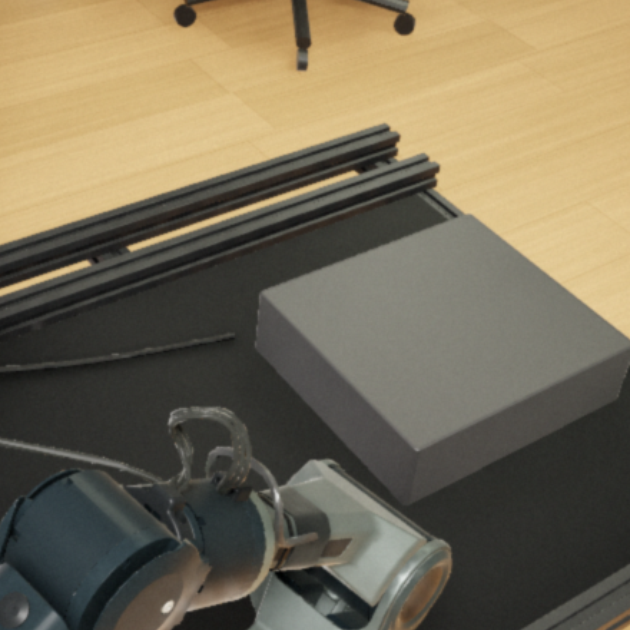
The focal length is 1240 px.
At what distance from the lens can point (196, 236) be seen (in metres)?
1.27

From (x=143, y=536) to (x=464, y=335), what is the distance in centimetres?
67.1

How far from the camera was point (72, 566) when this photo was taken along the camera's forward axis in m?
0.47

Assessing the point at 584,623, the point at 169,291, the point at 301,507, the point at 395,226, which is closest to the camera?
the point at 301,507

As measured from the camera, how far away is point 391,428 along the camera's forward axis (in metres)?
1.02

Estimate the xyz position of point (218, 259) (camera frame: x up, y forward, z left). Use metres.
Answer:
(0.057, 1.277, 0.100)

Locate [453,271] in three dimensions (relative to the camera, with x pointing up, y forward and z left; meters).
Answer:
(0.042, 1.188, -0.132)

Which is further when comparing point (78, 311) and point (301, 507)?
point (78, 311)

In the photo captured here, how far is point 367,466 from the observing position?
1.08 metres

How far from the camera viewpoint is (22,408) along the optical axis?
1.09m

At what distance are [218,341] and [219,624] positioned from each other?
31.6 centimetres

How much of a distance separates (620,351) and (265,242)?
389 millimetres

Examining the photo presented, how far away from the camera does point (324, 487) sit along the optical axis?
66.5 centimetres

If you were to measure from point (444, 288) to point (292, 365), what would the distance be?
163 millimetres

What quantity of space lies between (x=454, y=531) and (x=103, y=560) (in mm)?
603

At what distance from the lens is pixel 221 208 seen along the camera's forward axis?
1.34m

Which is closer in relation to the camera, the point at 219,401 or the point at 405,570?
the point at 405,570

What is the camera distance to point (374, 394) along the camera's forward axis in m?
1.05

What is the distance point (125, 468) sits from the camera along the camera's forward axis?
0.61m

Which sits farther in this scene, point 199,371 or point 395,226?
point 395,226

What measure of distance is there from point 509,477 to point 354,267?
0.24 m

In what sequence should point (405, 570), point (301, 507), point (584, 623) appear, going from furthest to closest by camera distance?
point (584, 623) > point (405, 570) > point (301, 507)

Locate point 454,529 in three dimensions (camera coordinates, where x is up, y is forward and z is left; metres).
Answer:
(-0.177, 1.038, -0.115)
